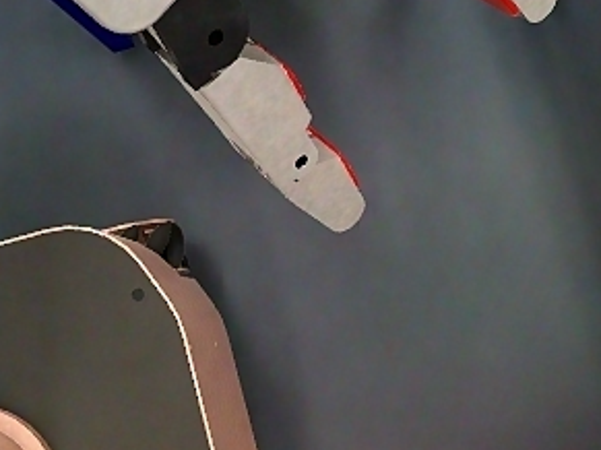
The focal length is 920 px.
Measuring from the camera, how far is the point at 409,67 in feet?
3.766

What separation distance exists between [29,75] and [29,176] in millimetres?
138

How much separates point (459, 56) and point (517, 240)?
0.776 feet

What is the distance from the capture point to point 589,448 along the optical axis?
42.44 inches

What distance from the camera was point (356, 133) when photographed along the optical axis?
1.148 metres

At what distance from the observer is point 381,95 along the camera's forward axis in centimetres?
114.9

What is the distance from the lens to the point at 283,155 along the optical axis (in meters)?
0.350

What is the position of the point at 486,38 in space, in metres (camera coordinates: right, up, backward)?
(0.229, 0.232, -1.139)

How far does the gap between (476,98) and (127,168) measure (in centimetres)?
45.1

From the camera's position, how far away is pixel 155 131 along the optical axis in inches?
46.58

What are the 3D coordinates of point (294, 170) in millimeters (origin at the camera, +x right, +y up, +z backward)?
(-3, 22, -359)

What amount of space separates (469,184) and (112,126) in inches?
18.23

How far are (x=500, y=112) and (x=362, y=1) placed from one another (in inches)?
8.84

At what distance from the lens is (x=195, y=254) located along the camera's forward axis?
3.806ft

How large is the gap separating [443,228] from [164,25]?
871 mm

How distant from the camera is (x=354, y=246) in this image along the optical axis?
1.135m

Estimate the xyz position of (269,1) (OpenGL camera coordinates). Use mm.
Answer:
(-40, 292, -1180)

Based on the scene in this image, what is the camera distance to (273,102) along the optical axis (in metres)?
0.330
